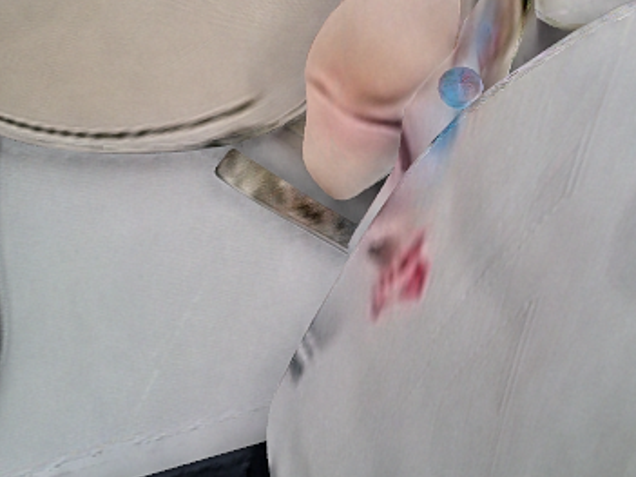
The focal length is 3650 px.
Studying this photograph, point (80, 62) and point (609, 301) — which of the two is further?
point (80, 62)

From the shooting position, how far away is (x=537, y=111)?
53.68 inches

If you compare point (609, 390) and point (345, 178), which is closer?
point (609, 390)

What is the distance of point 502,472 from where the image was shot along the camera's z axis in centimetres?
130.4

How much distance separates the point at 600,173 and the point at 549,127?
29mm

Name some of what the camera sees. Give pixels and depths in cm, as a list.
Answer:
- flat narrow bar [245, 167]: 143.3 cm

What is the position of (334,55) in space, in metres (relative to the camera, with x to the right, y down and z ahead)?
(0.006, -0.070, 1.399)

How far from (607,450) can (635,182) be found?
107 millimetres

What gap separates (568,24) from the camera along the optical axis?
139.0cm

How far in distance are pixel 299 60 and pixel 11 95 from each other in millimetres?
114

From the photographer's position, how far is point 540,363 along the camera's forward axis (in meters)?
1.32

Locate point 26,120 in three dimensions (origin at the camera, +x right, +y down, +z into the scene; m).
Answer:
(-0.115, -0.046, 1.437)

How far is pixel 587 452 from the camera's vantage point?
1294 mm

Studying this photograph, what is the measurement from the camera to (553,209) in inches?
52.90

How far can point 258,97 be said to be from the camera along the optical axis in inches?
56.59

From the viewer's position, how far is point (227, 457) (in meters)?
1.39

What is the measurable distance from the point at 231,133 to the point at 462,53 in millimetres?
105
